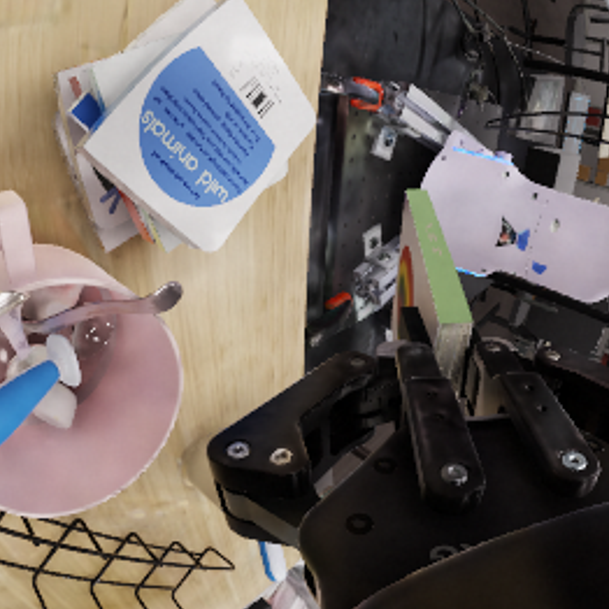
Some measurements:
<question>am i right that the surface at (x=280, y=584) is further from camera than the surface at (x=221, y=40)</question>
<answer>Yes</answer>
<question>i need the depth for the surface at (x=175, y=196)
(in centimetres) Round it.</question>
<answer>About 18 cm.</answer>
<question>Estimate how far from the lens the surface at (x=194, y=212) is. (in centimetres) Round it.</question>
<answer>19 cm, roughly.</answer>
<question>Would you say the surface at (x=470, y=110) or the surface at (x=135, y=579) is farther from the camera?</question>
<answer>The surface at (x=470, y=110) sits farther back.</answer>
<question>Estimate the distance from the camera to the surface at (x=405, y=491). (in centimetres) Round it.</question>
<answer>Around 7 cm.</answer>
